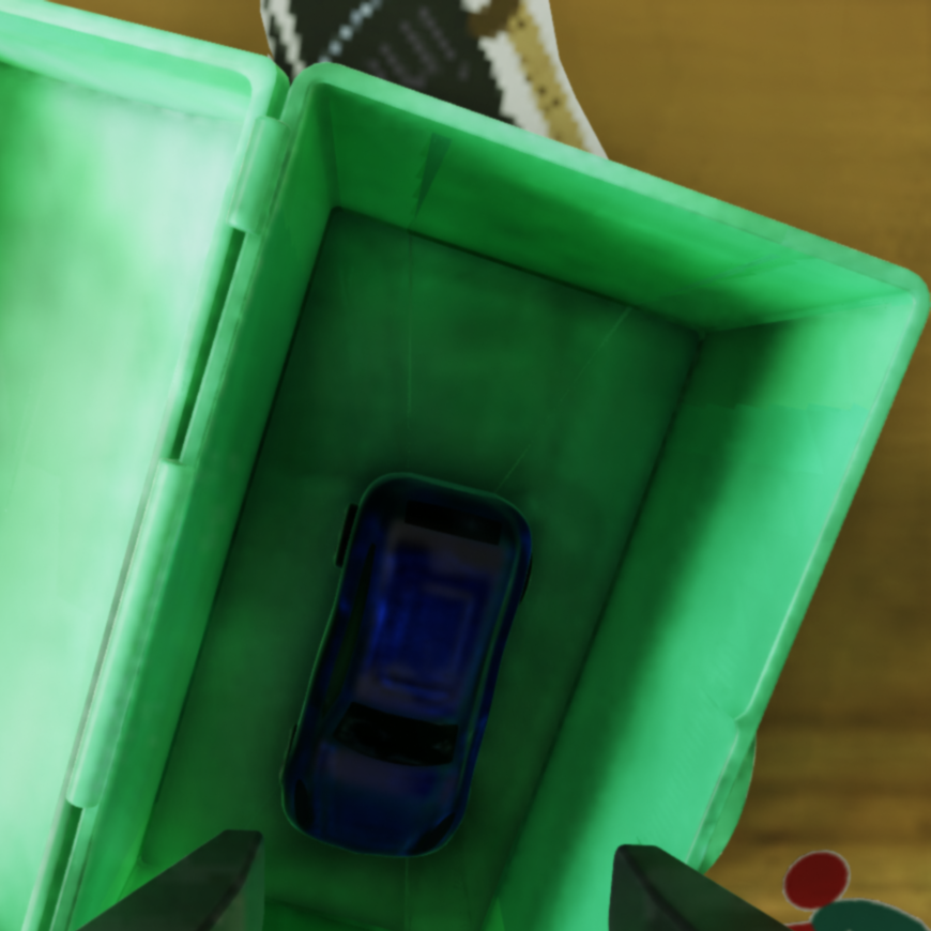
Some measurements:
Query: To get the tool pointing straight at the spot at [556, 157], which way do I go and by how much? A rough figure will do.
Result: 1 cm right and 8 cm up, roughly.
Query: How far does the hand have to reach forward to get level with the blue toy car seen at [422, 732]? A rough figure will do.
Result: 6 cm more.
Query: Distance, please: fingertips to the spot at [309, 888]. A rough figure will do.
Result: roughly 9 cm
Query: What is the projected distance from the fingertips to the spot at [119, 139] along the approach direction? A rough figure will do.
Result: It's 6 cm.
Query: Looking at the gripper, is the spot at [119, 139] off to its left or its right?
Result: Going by the photo, left.
Query: Find the gripper-frame vertical offset from the pointing axis to the spot at [119, 139]. A rough figure will do.
Result: Just 8 cm up.
